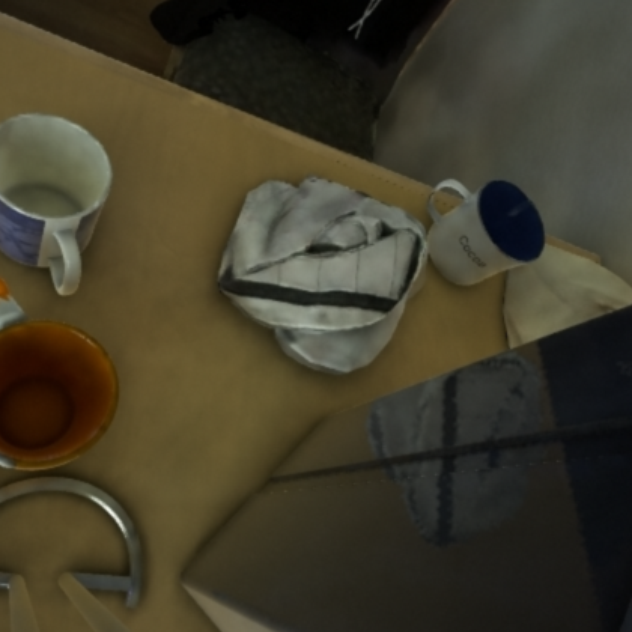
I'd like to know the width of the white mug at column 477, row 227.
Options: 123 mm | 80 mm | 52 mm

123 mm

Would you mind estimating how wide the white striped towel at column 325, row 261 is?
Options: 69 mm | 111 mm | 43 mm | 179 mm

179 mm

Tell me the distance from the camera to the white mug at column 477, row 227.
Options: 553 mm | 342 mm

553 mm

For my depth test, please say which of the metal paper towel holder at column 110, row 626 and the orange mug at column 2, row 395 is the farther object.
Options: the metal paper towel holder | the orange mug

the orange mug

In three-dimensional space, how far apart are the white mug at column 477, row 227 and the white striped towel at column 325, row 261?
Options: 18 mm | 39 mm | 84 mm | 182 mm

182 mm

